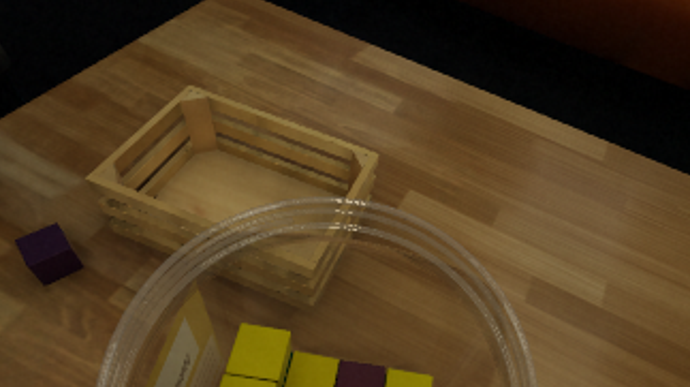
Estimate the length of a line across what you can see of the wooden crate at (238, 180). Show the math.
Actual span ≈ 15.0 cm
Edge pixels: (97, 192), (319, 132)
Span in pixels = √((319 − 97)² + (192 − 132)²) = 230 px
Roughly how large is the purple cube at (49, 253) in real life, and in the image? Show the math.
Actual span ≈ 3.3 cm
Edge pixels: (38, 231), (61, 277)
Span in pixels = √((61 − 38)² + (277 − 231)²) = 51 px
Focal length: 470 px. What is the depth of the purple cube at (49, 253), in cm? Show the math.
Depth = focal length × actual span / span in pixels = 470 × 3.3 / 51 = 30.4 cm
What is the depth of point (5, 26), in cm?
158.0
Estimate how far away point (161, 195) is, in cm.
36.6
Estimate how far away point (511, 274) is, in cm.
36.9
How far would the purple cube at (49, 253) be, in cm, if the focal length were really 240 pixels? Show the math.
Depth = focal length × actual span / span in pixels = 240 × 3.3 / 51 = 15.5 cm
